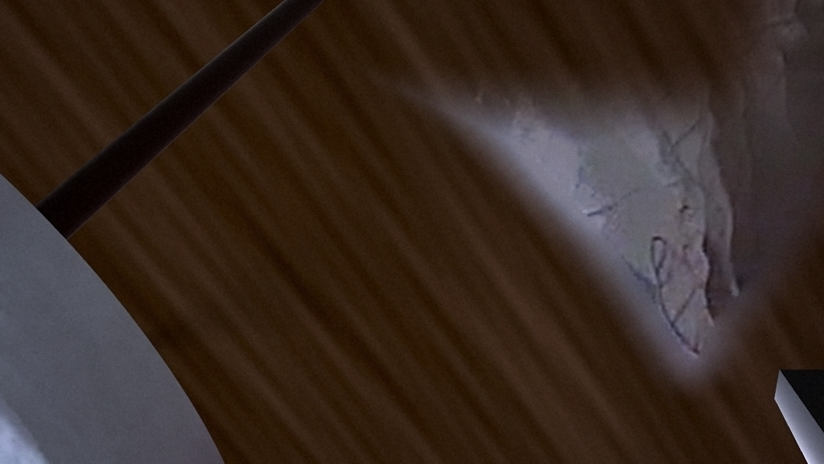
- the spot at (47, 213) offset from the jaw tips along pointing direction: 35.4cm
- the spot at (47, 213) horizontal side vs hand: Left
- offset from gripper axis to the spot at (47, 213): 17.7cm left and 11.8cm down
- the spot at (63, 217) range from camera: 47.8cm
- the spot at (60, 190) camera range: 49.2cm
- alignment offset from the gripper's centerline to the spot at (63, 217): 17.1cm left and 12.3cm down
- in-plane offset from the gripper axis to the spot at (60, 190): 17.8cm left and 11.5cm down
